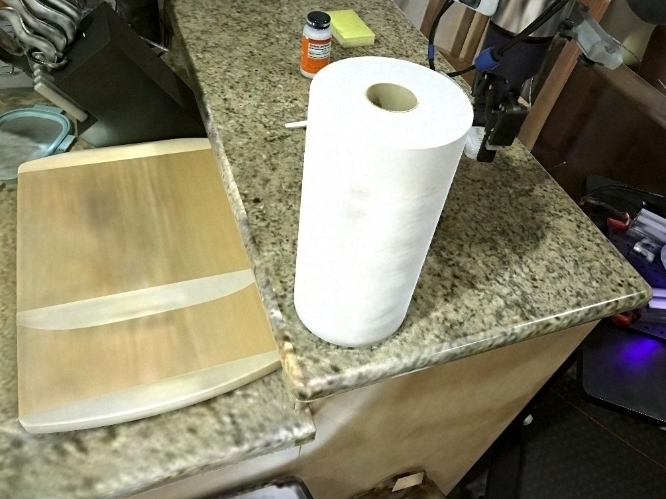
* **lens-to-surface at (354,199) distance:** 43.3 cm
* **lens-to-surface at (167,197) distance:** 84.1 cm
* **lens-to-knife block at (145,110) distance:** 88.1 cm
* **lens-to-yellow block at (349,28) distance:** 105.9 cm
